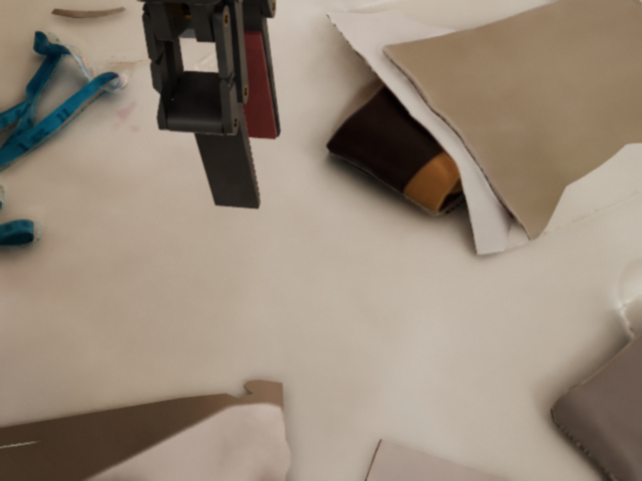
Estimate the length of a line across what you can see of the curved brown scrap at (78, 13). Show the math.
Actual span ≈ 4.6 cm
Edges: (55, 14), (120, 12)
Apparent span = √((120 - 55)² + (14 - 12)²) = 65 px
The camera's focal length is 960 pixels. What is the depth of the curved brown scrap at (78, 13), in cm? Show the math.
Distance = focal length × actual span / apparent span = 960 × 4.6 / 65 = 67.9 cm
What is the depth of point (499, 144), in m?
0.60
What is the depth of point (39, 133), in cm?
60.8
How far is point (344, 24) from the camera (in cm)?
66.7
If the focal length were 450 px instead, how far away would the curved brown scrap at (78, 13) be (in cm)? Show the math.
Distance = focal length × actual span / apparent span = 450 × 4.6 / 65 = 31.8 cm
